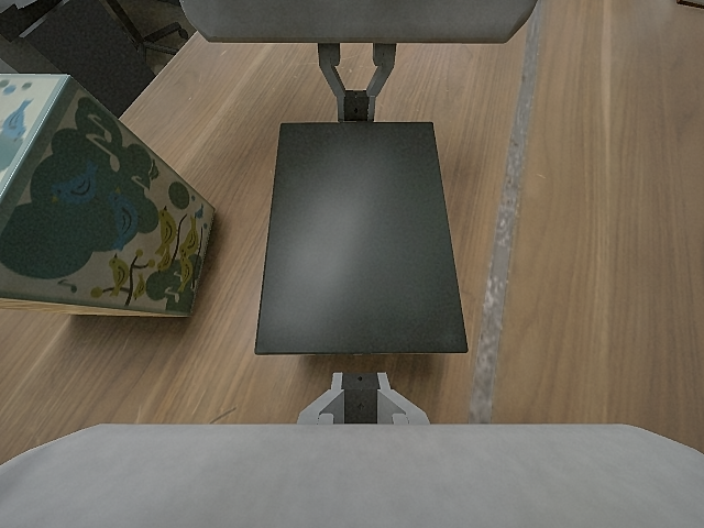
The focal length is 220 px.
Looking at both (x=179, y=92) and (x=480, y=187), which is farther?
(x=179, y=92)

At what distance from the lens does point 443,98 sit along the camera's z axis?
28.5 cm

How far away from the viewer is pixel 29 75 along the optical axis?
11.3 centimetres

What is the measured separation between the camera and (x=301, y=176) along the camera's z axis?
15.2 centimetres

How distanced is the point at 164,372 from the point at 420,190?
25.0 centimetres

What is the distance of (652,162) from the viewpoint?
0.254 metres

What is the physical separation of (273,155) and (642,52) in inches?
20.62

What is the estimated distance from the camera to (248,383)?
0.612ft

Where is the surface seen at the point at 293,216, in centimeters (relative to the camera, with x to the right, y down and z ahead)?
(-3.7, -3.0, 14.2)

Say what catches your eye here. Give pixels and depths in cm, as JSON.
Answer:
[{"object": "black lid", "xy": [371, 212], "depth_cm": 14.3}]

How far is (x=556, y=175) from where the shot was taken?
24.9 cm

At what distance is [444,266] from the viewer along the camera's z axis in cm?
13.2

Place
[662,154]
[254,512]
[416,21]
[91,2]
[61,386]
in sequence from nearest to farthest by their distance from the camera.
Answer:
1. [254,512]
2. [416,21]
3. [61,386]
4. [662,154]
5. [91,2]

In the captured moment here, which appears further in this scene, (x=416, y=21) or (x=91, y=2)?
(x=91, y=2)

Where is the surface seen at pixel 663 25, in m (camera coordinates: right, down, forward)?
(0.456, -0.348, 0.329)

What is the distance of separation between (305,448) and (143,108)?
1.347 feet

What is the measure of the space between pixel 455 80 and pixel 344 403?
0.385m

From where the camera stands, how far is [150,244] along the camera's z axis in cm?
16.1
